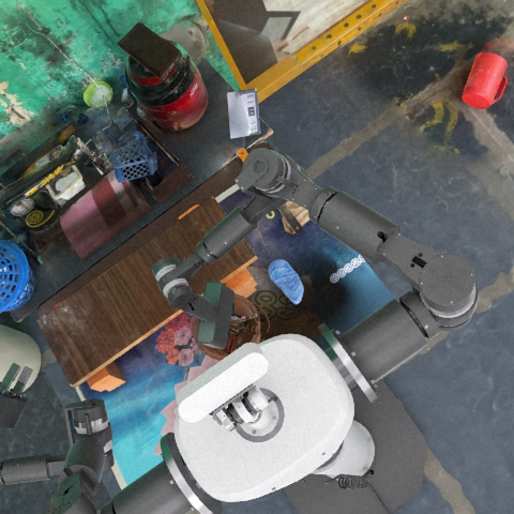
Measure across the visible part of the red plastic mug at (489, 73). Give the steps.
Real size: about 20.8 cm
Opposite edges: (477, 108), (497, 54)
Size in the image = sqrt((497 - 477)^2 + (108 - 54)^2) = 58 px
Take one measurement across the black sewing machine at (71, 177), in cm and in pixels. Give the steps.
Real size: about 32.5 cm
Opposite edges: (15, 220), (102, 155)
Size in the image = sqrt((102 - 15)^2 + (220 - 155)^2) = 109 px
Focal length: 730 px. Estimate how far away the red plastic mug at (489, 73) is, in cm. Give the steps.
Distance from the camera = focal length * real size / size in the image = 730 * 20.8 / 58 = 261.8 cm
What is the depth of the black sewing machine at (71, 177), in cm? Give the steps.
Distance from the camera = focal length * real size / size in the image = 730 * 32.5 / 109 = 217.7 cm
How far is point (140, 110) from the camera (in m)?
2.147
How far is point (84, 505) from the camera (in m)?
1.314
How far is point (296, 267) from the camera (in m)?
2.001
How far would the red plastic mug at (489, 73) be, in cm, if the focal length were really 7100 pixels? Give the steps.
Distance from the camera = focal length * real size / size in the image = 7100 * 20.8 / 58 = 2546.2 cm
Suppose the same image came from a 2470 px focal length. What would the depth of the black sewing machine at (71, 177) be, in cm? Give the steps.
Distance from the camera = focal length * real size / size in the image = 2470 * 32.5 / 109 = 736.5 cm
